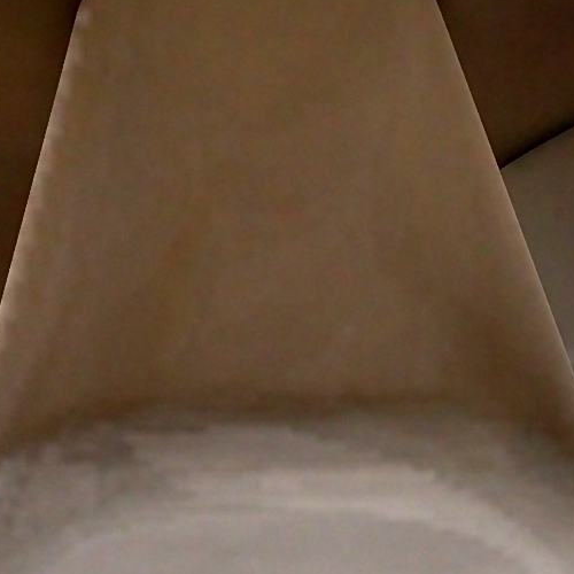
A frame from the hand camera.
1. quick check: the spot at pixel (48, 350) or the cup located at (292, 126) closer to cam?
spot at pixel (48, 350)
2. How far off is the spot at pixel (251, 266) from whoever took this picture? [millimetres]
98
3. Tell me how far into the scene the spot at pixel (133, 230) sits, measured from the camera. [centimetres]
10.6
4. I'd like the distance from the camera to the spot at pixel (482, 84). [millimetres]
234
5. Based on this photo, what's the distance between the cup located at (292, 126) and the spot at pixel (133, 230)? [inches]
1.3
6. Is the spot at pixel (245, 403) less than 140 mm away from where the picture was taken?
yes
